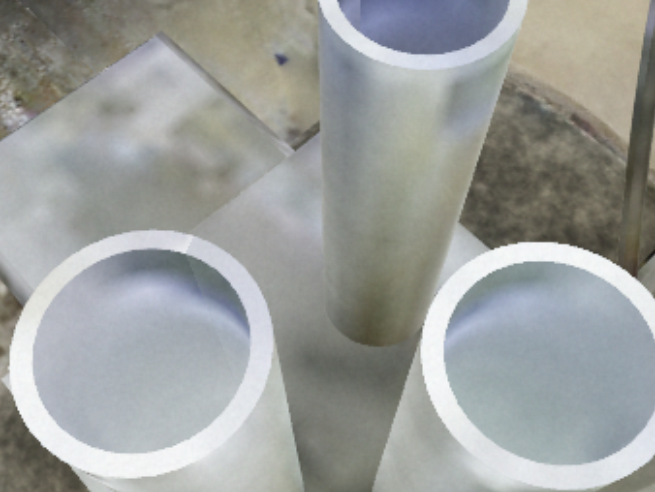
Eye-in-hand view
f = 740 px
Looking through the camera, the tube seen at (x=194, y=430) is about 24.2 cm away.
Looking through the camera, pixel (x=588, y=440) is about 15.7 cm away.
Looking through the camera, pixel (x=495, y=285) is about 14.2 cm away.
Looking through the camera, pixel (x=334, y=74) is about 17.2 cm away.
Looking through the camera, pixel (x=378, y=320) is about 27.7 cm away.
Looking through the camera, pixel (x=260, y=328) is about 12.9 cm away.
